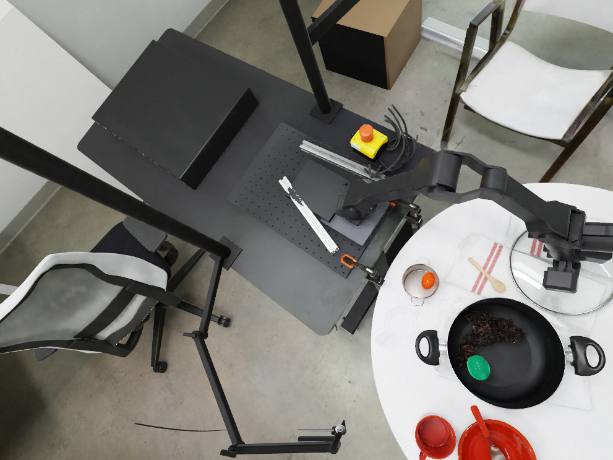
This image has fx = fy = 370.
Q1. Roughly how far is the desk chair at x=81, y=290 from the clear measuring cup at x=402, y=327 in the actual scene (centimeters)?
A1. 104.2

Q2. Which is the more distant of the green toy broccoli at x=477, y=370 and the yellow emergency stop box at x=371, y=152?
A2. yellow emergency stop box

Q3. Between the point at x=321, y=41 and the metal container at x=412, y=272, what's closest to the camera?
A3. metal container at x=412, y=272

Q4. Camera-wise, the desk chair at x=81, y=290 or the red striped towel at x=484, y=253, which is closer?
A4. red striped towel

Q5. Tell me the distance from the camera to the white chair at x=548, y=93. Measure in centimeters.
A5. 142.9

Q6. which of the black pot at x=529, y=381 and the point at x=587, y=158 does the camera see from farther away
A6. point at x=587, y=158

